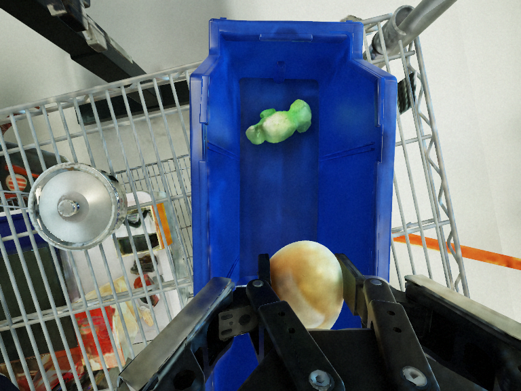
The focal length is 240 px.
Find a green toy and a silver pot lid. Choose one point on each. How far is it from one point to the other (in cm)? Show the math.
Green toy: pixel (300, 114), depth ≈ 25.8 cm
Silver pot lid: pixel (81, 203), depth ≈ 26.0 cm
Offset in the image plane ≈ 26.1 cm
Depth offset = 26.0 − 25.8 = 0.2 cm
Straight-line distance = √(offset in the image plane² + depth offset²) = √(26.1² + 0.2²) = 26.1 cm
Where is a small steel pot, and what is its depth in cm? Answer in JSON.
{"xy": [121, 203], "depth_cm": 27.4}
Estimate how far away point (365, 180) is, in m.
0.18
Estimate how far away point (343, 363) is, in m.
0.07
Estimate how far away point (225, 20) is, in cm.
20.9
